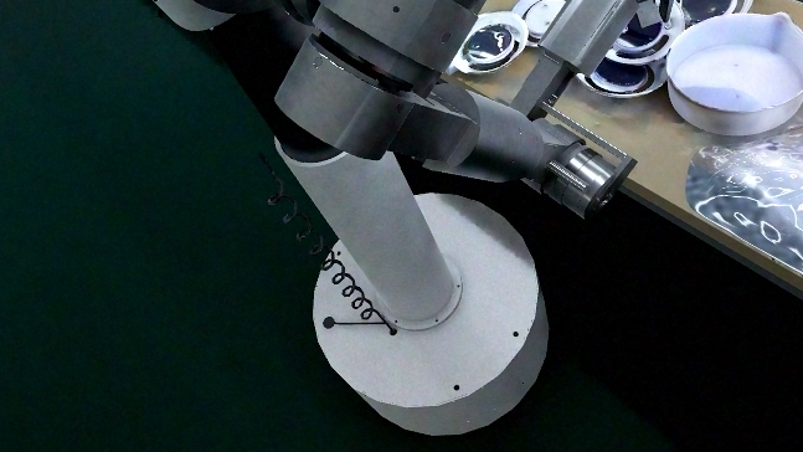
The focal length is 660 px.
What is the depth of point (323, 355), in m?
1.77
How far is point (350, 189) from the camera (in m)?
1.02
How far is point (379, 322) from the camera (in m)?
1.45
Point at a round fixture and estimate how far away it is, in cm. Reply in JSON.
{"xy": [484, 46], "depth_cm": 113.1}
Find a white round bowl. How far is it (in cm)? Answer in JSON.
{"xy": [726, 61], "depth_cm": 98.0}
